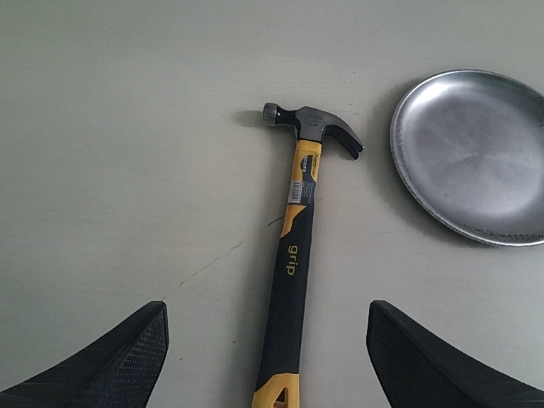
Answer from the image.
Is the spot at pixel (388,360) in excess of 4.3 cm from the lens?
Yes.
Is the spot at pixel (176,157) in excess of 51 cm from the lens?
No.
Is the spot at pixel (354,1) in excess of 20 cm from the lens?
Yes.
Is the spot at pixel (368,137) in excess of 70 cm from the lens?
No.
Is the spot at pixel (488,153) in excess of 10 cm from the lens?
Yes.
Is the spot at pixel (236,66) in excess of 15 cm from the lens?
Yes.
